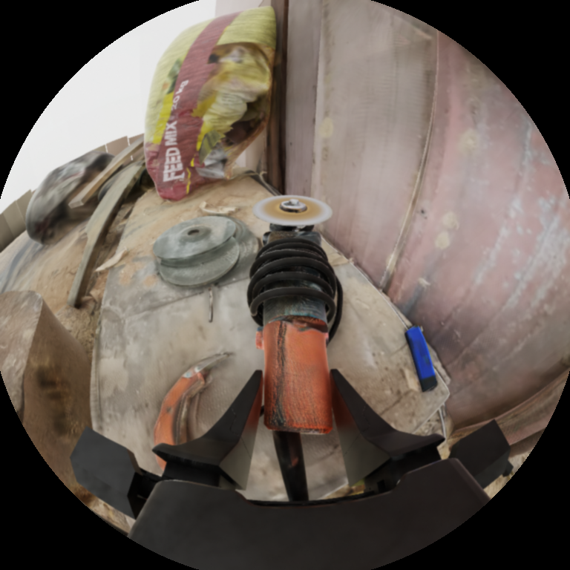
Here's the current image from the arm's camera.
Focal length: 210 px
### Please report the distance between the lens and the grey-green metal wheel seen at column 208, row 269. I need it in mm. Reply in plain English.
Maybe 254 mm.

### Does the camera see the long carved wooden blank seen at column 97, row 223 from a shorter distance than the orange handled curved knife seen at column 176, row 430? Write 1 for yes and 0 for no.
0

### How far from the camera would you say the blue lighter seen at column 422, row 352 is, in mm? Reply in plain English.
177 mm.

